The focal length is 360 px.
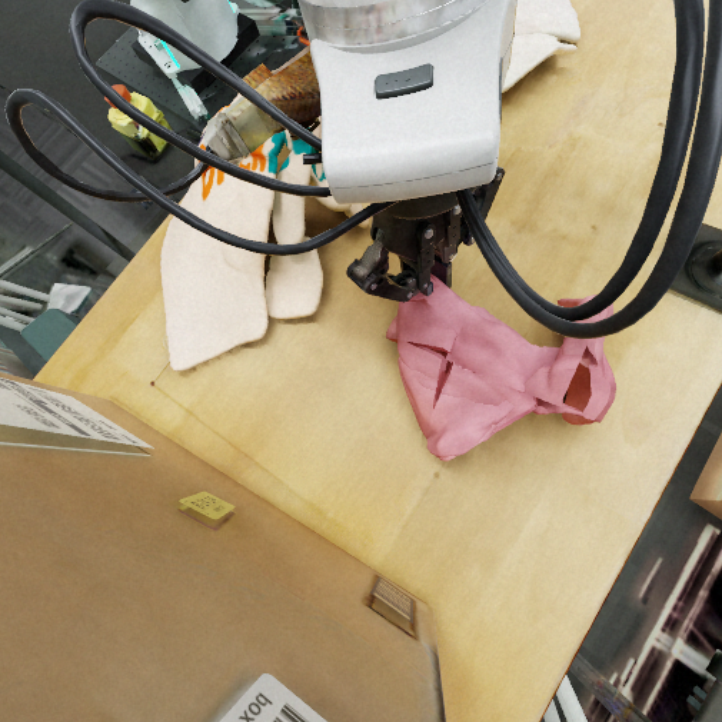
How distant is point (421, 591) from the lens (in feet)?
0.97

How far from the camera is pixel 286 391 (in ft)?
1.21

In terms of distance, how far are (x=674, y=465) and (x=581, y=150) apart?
0.32 m

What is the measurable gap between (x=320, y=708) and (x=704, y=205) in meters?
0.18

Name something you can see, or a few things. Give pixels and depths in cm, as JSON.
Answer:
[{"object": "pink cloth", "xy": [452, 338], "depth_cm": 28.5}]

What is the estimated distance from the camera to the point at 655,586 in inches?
38.57

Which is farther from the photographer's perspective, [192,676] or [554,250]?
[554,250]

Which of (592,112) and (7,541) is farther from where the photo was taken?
(592,112)

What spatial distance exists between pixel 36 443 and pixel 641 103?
0.61 meters

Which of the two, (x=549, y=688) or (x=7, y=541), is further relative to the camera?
(x=549, y=688)

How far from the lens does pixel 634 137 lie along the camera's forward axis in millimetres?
395

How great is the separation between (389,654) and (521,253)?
0.35 meters

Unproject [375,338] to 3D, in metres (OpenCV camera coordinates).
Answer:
(0.012, -0.022, 0.370)

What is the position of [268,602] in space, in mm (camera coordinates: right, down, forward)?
(-45, 116, 167)

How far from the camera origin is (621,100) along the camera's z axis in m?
0.41

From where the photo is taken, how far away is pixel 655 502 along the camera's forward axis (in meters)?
0.29

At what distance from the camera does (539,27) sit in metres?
0.42

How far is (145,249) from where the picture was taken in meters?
0.45
